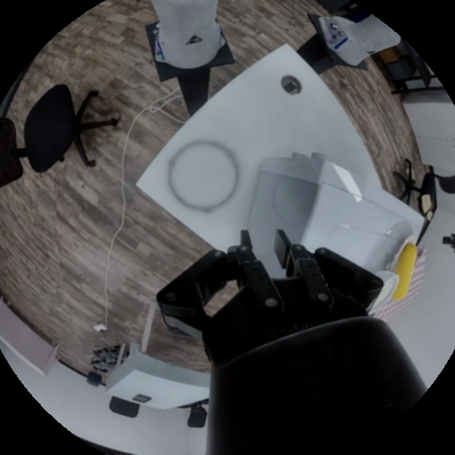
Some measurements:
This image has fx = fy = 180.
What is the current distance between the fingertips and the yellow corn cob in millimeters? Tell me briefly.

Distance is 388 mm.

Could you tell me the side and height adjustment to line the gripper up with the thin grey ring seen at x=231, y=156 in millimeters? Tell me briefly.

25 mm left and 80 mm up.

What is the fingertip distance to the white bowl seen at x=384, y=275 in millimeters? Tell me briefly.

Roughly 289 mm.

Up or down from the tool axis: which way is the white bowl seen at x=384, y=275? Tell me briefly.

The gripper should go down.

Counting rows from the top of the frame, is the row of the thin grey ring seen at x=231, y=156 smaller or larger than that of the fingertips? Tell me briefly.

The row number is smaller for the thin grey ring seen at x=231, y=156.

